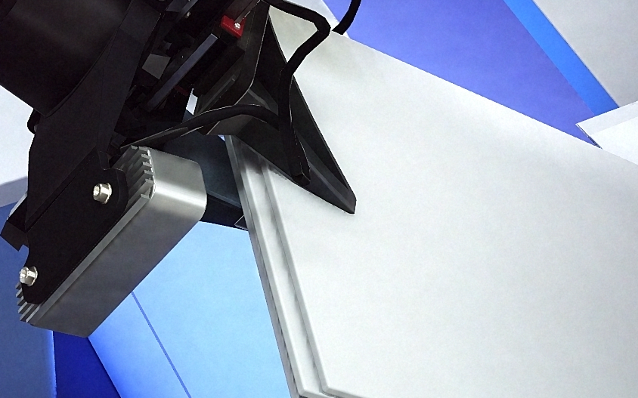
[INFO] point x=119, y=366-point x=532, y=160 closer to camera: Point x=532, y=160
[INFO] point x=189, y=385 range from camera: 1.764 metres
[INFO] point x=440, y=174 vs point x=313, y=37 farther: Point x=440, y=174
[INFO] camera range to point x=277, y=193: 0.632 metres
